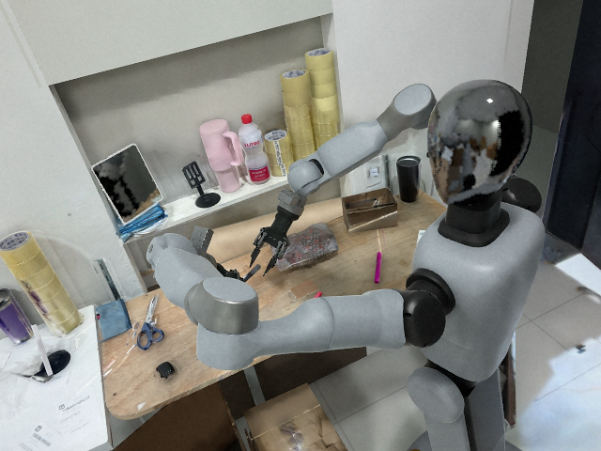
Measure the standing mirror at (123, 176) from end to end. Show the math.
Actual size ≈ 21.0 cm
Edge pixels: (111, 154), (143, 212)
Size in the image = √((143 - 111)² + (212 - 154)²) = 66 px
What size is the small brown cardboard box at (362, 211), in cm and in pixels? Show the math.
Actual size ≈ 19.8 cm
Edge pixels: (342, 214), (397, 206)
Size in the image = √((397 - 342)² + (214 - 206)²) = 56 px
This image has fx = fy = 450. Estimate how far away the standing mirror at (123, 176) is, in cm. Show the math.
Depth = focal length × actual size / size in the image = 450 × 21.0 / 66 = 143.2 cm
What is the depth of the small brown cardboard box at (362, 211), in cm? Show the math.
Depth = focal length × actual size / size in the image = 450 × 19.8 / 56 = 159.1 cm
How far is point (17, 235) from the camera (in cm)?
128.3
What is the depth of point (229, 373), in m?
1.21
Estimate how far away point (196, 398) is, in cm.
151.7
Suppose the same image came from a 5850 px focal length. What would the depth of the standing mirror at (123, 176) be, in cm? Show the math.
Depth = focal length × actual size / size in the image = 5850 × 21.0 / 66 = 1861.4 cm
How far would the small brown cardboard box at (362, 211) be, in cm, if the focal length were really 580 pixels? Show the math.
Depth = focal length × actual size / size in the image = 580 × 19.8 / 56 = 205.1 cm
